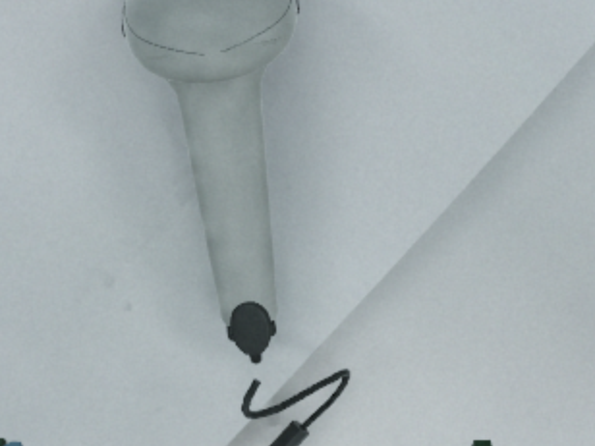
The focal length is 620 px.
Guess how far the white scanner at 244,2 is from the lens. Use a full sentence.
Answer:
From the lens, the white scanner at 244,2 is about 226 millimetres away.
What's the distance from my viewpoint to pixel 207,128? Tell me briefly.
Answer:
In camera coordinates, pixel 207,128 has a depth of 245 millimetres.
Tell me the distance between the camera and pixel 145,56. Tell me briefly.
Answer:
Pixel 145,56 sits 228 millimetres from the camera.
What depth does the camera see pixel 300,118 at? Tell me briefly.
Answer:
The camera depth at pixel 300,118 is 305 millimetres.
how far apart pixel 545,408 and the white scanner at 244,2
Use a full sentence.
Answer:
The straight-line distance between pixel 545,408 and the white scanner at 244,2 is 349 millimetres.
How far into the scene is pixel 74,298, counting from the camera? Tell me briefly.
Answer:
The camera is separated from pixel 74,298 by 319 millimetres.
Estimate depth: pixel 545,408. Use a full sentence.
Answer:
The estimated depth of pixel 545,408 from the camera is 415 millimetres.
